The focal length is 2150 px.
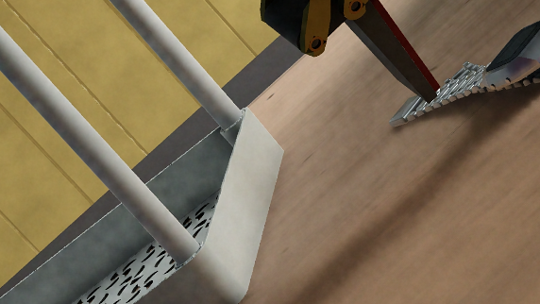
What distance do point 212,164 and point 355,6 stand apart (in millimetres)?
283

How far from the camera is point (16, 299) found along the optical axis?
1.085m

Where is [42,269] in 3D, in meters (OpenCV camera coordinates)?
(-0.114, 0.059, 1.077)

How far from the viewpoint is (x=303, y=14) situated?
766 mm

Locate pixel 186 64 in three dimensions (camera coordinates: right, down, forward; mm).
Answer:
(-39, -41, 1012)

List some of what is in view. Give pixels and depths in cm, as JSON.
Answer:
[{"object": "silver wristwatch", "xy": [519, 60], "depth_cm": 82.4}]

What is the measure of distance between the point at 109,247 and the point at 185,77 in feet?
0.348

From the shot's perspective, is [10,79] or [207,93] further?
[207,93]

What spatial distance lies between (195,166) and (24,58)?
19.8 cm

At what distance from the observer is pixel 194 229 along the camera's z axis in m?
1.020

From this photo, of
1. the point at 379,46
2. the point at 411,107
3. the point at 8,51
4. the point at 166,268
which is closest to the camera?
the point at 379,46

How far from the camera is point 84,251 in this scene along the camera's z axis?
107.0cm

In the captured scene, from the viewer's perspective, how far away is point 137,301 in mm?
890

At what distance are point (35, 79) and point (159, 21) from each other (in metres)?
0.155

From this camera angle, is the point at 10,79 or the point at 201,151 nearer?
the point at 10,79

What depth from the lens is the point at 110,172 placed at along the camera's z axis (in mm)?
874

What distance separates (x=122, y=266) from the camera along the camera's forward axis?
106.6 centimetres

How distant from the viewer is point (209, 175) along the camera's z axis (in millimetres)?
1046
